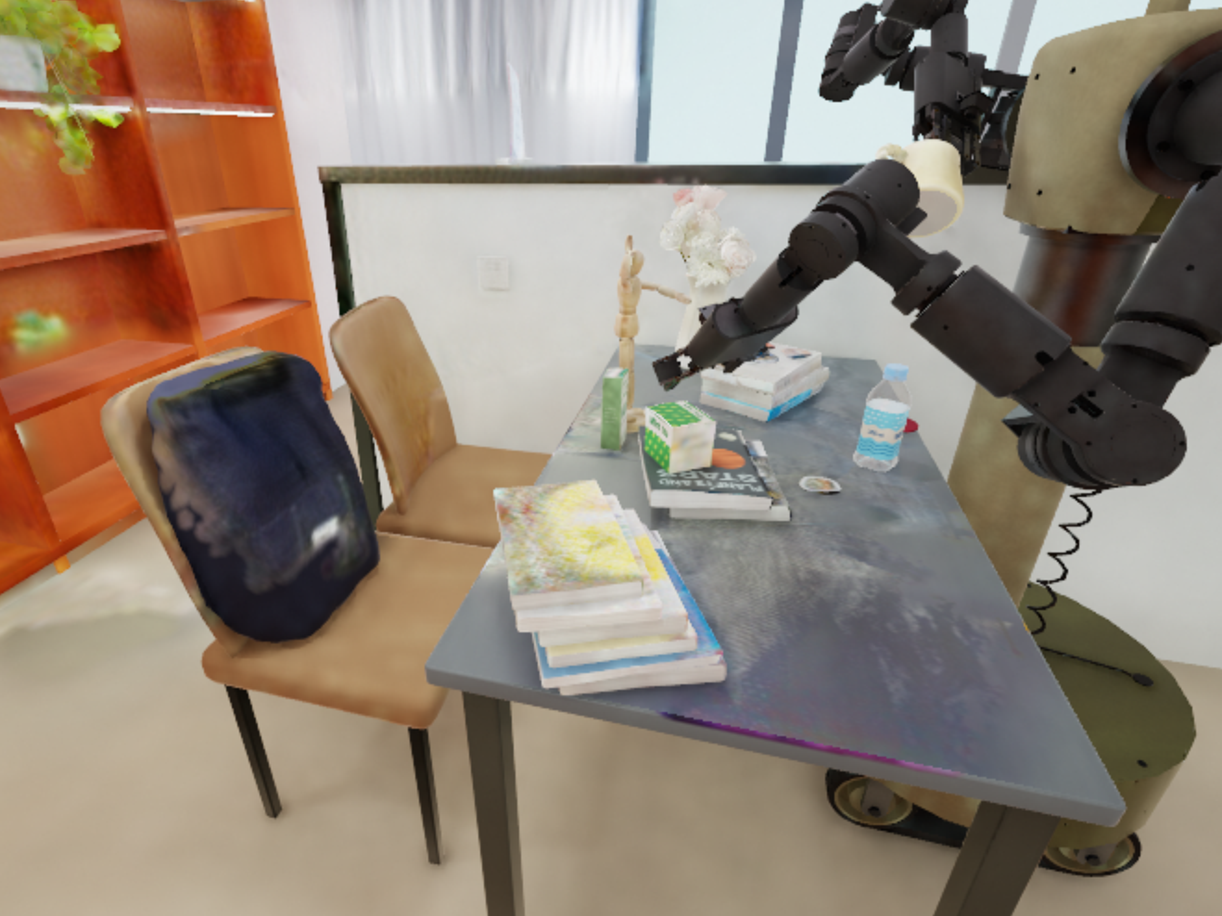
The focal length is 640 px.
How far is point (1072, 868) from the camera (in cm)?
116.0
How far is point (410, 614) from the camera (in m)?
1.186
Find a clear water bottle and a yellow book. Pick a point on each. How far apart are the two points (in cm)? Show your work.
Clear water bottle: pixel (876, 440), depth ≈ 100.5 cm
Yellow book: pixel (547, 540), depth ≈ 66.8 cm
Difference across the image ≈ 53.0 cm
Depth difference = 100.5 - 66.8 = 33.7 cm
Distance = √(difference across the image² + depth difference²) = √(53.0² + 33.7²) = 62.8 cm
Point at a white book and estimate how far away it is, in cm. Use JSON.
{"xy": [789, 371], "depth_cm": 122.0}
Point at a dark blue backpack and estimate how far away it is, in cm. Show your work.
Location: (286, 477)
Opposite edges: (219, 365), (309, 635)
Size in the image = √((309 - 219)² + (635 - 365)²) = 285 px
Physical size ≈ 49.5 cm
Depth = focal length × physical size / size in the image = 640 × 49.5 / 285 = 111.2 cm
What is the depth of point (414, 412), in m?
1.679
